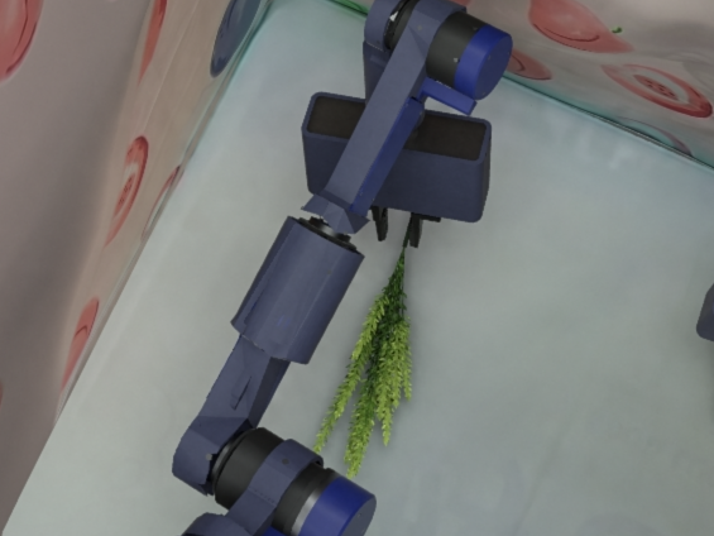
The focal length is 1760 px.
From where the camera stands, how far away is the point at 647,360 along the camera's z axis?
162.3cm

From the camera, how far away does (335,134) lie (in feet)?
4.620

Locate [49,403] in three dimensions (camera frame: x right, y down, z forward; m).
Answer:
(-0.275, 0.121, 1.570)

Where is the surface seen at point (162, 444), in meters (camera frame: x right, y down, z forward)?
(-0.178, 0.162, 1.612)

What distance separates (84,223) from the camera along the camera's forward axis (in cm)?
139.4

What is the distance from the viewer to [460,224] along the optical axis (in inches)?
65.21

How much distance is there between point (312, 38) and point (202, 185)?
180mm

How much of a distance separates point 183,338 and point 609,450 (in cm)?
40.5

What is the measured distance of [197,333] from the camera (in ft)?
5.368

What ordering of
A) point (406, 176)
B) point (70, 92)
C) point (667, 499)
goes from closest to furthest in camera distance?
point (70, 92) → point (406, 176) → point (667, 499)

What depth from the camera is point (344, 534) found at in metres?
1.249

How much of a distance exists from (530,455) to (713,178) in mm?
317

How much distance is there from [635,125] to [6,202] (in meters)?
0.699

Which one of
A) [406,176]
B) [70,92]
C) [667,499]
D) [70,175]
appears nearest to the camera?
[70,92]

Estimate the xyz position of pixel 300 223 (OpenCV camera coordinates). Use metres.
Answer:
(-0.043, -0.034, 1.315)

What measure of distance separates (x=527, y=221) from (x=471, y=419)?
7.66 inches

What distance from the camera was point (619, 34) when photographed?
51.98 inches

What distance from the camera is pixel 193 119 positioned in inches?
65.12

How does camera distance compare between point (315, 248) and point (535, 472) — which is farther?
point (535, 472)

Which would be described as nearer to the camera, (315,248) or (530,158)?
(315,248)

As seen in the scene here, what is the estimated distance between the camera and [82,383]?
5.337ft

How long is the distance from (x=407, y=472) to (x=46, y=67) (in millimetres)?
616
